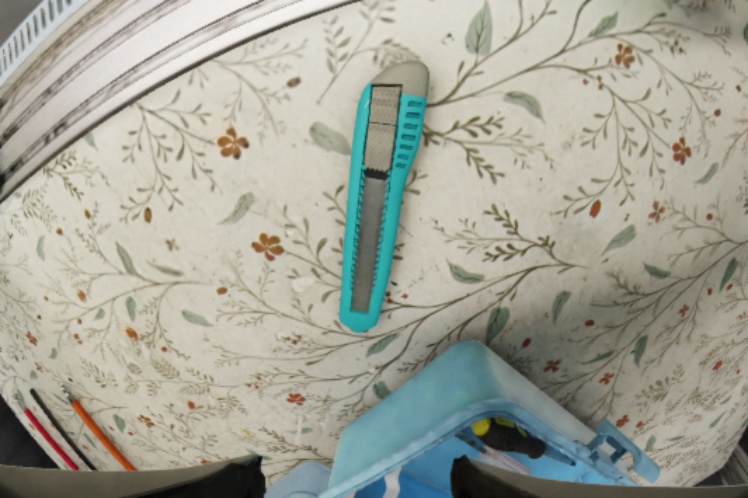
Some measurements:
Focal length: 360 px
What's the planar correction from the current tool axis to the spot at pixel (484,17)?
2.5 inches to the right; 7.4 inches up
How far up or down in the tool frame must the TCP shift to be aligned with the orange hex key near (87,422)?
5.3 inches down
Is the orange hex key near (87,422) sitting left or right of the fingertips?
Left
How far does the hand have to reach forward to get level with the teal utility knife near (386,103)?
About 3.1 inches
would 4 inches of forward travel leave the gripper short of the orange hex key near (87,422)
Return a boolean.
True
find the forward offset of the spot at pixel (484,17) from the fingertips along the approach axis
About 2.8 inches
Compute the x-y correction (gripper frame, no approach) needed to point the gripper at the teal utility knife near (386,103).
0.4 inches to the right; 5.3 inches up
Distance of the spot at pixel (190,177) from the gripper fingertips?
About 7.5 inches
